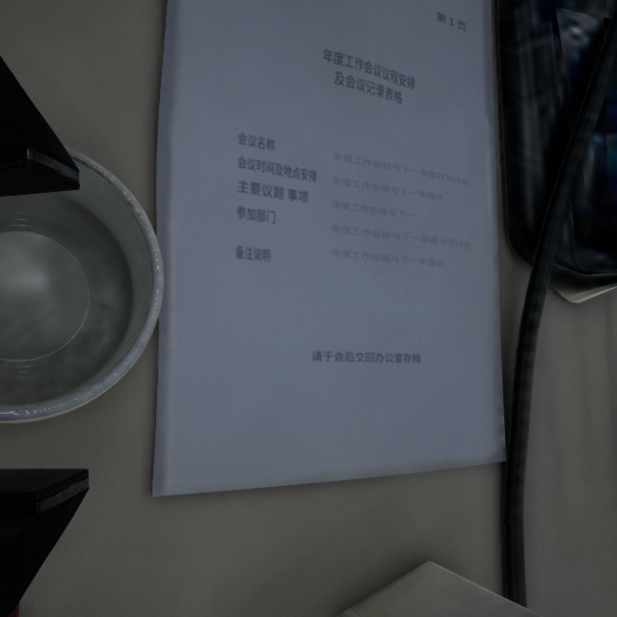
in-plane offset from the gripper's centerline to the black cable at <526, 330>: right 18 cm and down 0 cm
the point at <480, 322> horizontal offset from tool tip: right 15 cm
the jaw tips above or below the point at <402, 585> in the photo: above
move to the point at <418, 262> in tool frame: right 11 cm, up 4 cm and forward 18 cm
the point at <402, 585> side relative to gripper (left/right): right
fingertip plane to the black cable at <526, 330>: 20 cm
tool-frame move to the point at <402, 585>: right 10 cm, down 14 cm and forward 16 cm
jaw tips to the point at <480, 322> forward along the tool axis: 21 cm
